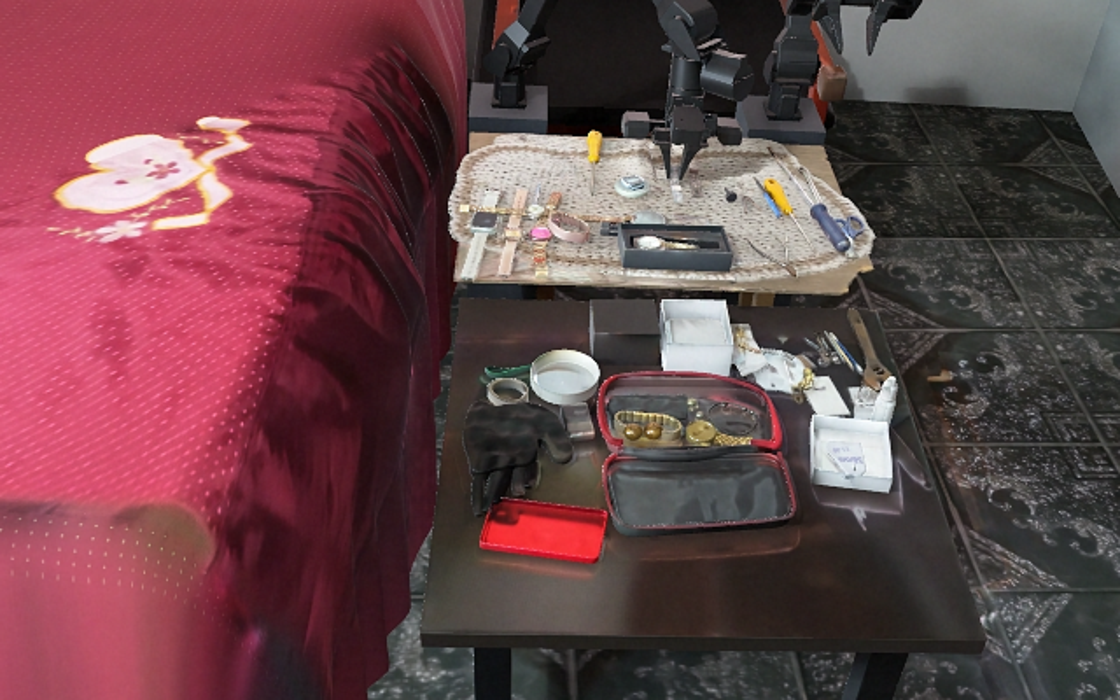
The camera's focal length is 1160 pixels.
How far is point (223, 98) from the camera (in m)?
1.810
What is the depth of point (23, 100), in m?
1.796
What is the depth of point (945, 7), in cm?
320.6
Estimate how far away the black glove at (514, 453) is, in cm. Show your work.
Physical span ≈ 13.1 cm
Endpoints: (469, 460), (572, 445)
Span in pixels = √((572 - 469)² + (460 - 445)²) = 104 px
Depth = focal length · physical span / span in pixels = 1160 · 13.1 / 104 = 146.1 cm
